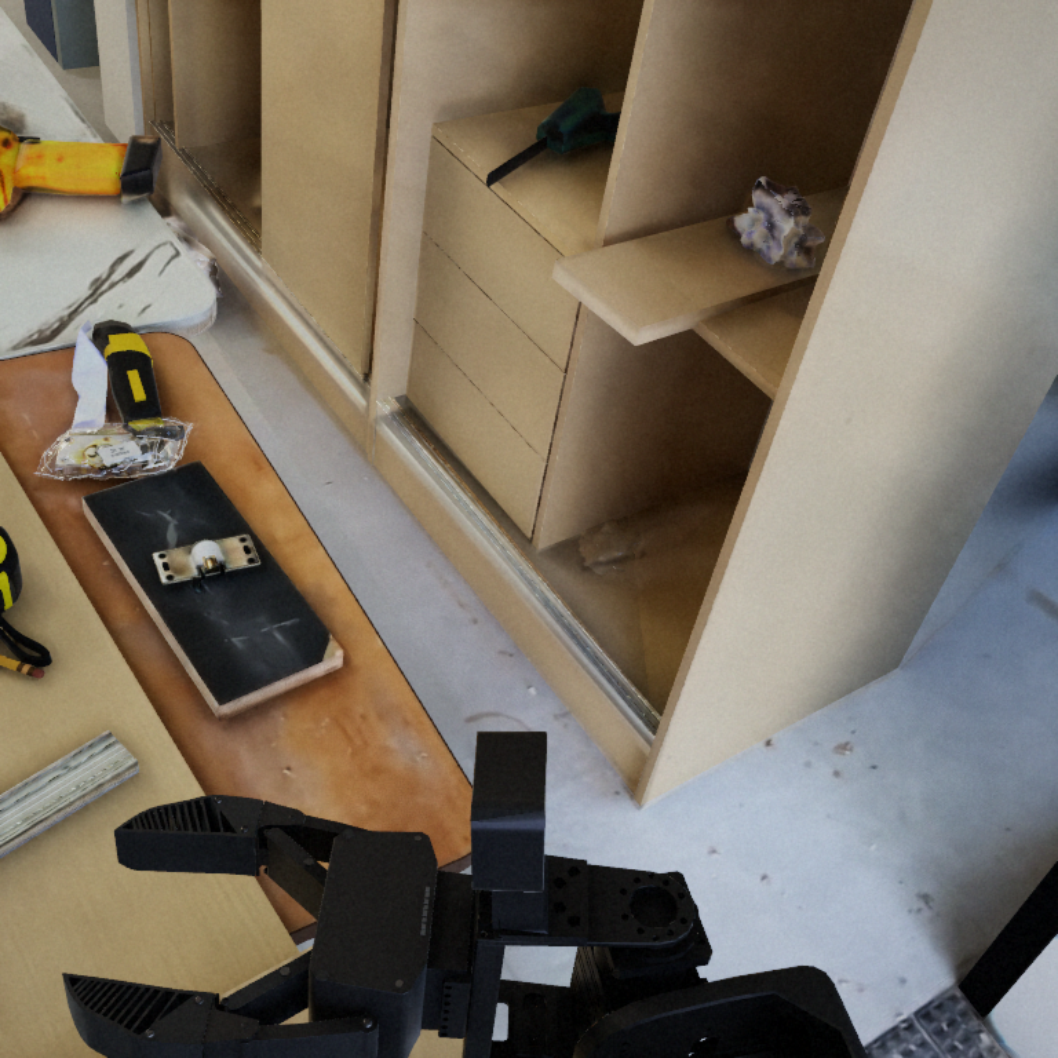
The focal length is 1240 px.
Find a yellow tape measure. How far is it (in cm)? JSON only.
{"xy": [10, 557], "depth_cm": 88.7}
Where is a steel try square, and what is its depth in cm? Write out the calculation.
Pixel: (105, 756)
Edges: (43, 768), (72, 814)
Apparent size = √((72 − 43)² + (814 − 768)²) = 54 px
Physical size ≈ 3.5 cm
Depth = focal length × physical size / apparent size = 1240 × 3.5 / 54 = 80.4 cm
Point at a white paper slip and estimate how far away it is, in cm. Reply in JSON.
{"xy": [88, 409], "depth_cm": 108.6}
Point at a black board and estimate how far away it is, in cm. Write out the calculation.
Pixel: (236, 648)
Edges: (153, 619), (265, 547)
Apparent size = √((265 − 153)² + (619 − 547)²) = 133 px
Physical size ≈ 10.6 cm
Depth = focal length × physical size / apparent size = 1240 × 10.6 / 133 = 98.8 cm
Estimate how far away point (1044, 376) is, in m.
1.651
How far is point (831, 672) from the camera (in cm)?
191.8
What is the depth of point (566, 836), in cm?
176.2
